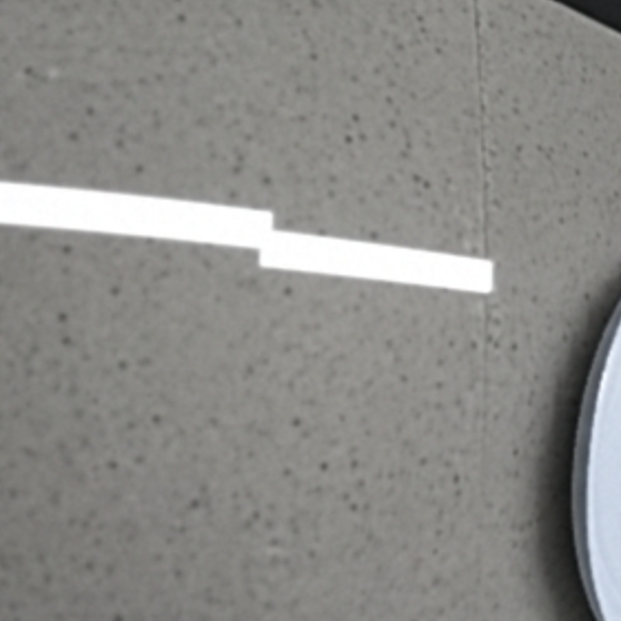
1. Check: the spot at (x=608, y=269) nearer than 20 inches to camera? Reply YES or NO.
YES.
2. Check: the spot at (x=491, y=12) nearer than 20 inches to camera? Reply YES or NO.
YES.
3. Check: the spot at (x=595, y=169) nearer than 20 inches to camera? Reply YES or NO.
YES.
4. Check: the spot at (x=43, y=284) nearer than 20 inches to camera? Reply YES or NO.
YES.
